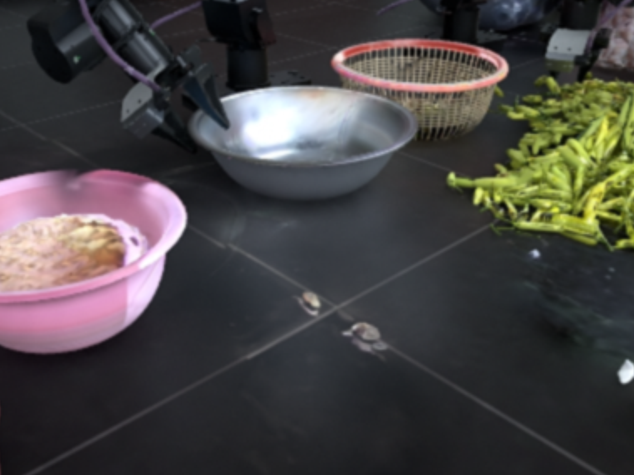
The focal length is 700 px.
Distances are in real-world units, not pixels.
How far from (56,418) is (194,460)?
0.115 m

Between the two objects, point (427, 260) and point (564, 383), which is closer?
point (564, 383)

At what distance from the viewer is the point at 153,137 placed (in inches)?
39.36

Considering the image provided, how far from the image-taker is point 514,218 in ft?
2.542

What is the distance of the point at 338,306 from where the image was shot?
24.87 inches

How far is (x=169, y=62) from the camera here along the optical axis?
818 mm

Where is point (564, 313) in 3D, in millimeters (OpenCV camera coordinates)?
(219, 68, 627)

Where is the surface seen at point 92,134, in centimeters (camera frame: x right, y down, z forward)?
(-32.7, -15.0, 101.1)

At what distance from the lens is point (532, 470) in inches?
18.36

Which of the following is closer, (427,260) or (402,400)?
(402,400)

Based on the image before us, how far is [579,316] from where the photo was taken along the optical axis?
2.044ft

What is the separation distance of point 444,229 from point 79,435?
17.30 inches

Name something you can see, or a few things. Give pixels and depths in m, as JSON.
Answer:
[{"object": "basket", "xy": [352, 76], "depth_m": 0.937}, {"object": "steel bowl", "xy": [278, 149], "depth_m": 0.943}, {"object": "pink basin", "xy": [104, 303], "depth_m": 0.523}]

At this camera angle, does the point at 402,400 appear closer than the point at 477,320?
Yes

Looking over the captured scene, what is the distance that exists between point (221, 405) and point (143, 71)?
451 mm

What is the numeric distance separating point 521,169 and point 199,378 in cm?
49.3

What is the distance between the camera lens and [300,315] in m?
0.619

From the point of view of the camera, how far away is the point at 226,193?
2.755 ft
